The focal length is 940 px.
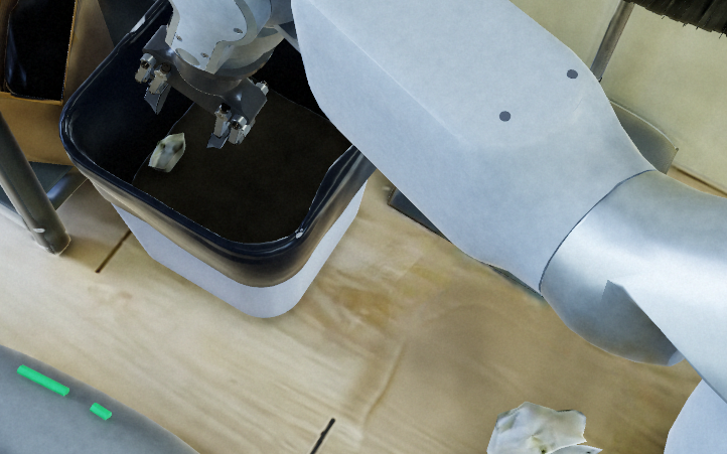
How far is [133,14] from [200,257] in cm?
36.7

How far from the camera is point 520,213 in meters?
0.37

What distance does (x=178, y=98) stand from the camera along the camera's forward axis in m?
0.97

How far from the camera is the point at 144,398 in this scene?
956 mm

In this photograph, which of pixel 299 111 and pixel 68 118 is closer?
pixel 68 118

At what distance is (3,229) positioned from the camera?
3.381ft

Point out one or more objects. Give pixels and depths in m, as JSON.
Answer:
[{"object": "small rubbish scrap", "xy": [166, 148], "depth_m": 0.905}]

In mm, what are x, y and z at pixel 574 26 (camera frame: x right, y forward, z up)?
(225, 1000, 213)

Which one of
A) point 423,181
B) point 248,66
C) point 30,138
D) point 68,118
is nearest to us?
point 423,181

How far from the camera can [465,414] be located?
3.153 feet

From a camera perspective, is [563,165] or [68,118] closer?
[563,165]

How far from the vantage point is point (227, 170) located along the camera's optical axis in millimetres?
928

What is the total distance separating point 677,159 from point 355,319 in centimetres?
42.1

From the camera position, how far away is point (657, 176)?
0.37 metres

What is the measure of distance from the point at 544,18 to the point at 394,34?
662mm

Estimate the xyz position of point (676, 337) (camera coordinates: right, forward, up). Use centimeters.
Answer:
(10.8, 32.9, -3.8)

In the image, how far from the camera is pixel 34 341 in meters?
0.98

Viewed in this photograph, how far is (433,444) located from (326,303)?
183 mm
